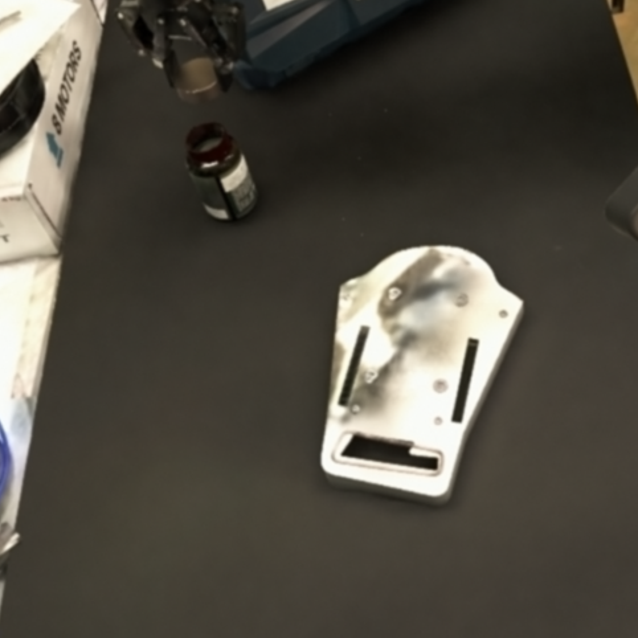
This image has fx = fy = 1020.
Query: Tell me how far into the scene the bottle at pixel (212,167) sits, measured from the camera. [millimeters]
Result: 1117 mm
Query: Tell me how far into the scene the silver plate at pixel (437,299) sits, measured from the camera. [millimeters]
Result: 1038 mm
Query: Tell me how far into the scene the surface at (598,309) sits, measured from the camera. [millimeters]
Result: 1018 mm
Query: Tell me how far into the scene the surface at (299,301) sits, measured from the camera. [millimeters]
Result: 1102 mm
